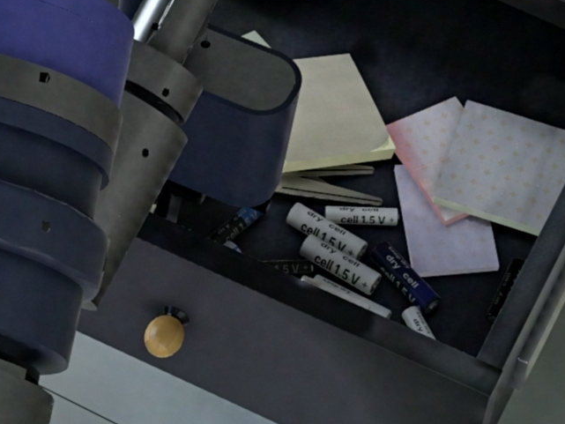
Along the camera's viewing axis, the small white battery at (386, 214) is 1.68 m out.
The estimated depth of the lilac notepad at (466, 235) from the camera is 1.68 m.
The distance between the lens and the scissors at (302, 190) is 1.68 m.
The Euclidean distance from the lilac notepad at (466, 235) to the scissors at (302, 190) measures 0.10 m.
Seen from the camera, the dark blue battery at (405, 278) lies at a depth of 1.65 m.
